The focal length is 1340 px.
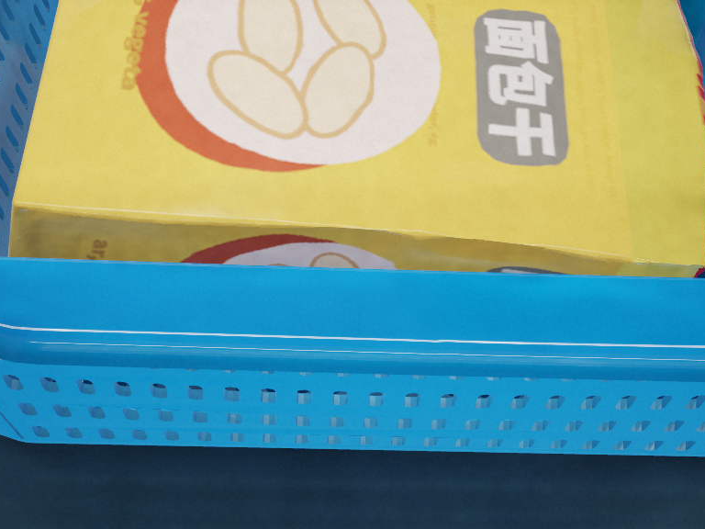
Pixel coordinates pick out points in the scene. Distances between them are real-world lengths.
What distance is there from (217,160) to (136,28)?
0.042m

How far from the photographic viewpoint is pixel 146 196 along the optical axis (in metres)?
0.283

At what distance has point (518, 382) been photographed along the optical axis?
0.872 ft

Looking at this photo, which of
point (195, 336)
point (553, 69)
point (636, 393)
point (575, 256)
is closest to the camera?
point (195, 336)

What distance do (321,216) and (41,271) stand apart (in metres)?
0.077

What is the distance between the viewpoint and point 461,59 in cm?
31.8

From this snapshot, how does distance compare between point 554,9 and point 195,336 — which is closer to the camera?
point 195,336

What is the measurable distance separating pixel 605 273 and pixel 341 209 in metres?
0.061

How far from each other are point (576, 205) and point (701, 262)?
0.030 metres

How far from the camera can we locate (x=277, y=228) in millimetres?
291

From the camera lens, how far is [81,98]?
0.295 metres

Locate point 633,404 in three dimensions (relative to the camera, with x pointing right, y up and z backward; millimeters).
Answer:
(58, -29, -278)

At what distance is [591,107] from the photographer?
1.030 ft

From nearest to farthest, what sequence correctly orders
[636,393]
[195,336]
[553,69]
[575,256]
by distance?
[195,336]
[636,393]
[575,256]
[553,69]

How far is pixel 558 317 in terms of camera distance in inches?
8.80

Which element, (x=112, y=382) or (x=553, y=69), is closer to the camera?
(x=112, y=382)

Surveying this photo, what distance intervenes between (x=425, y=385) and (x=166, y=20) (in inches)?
4.24

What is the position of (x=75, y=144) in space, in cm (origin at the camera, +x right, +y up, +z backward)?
(-5.9, 2.5, -28.7)

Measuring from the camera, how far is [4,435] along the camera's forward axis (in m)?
0.313

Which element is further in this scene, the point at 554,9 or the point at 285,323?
the point at 554,9

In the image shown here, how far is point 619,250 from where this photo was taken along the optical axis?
28.9 cm

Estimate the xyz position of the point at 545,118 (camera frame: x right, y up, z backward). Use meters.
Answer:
(0.045, 0.034, -0.310)

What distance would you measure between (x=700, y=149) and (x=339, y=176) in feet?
0.277
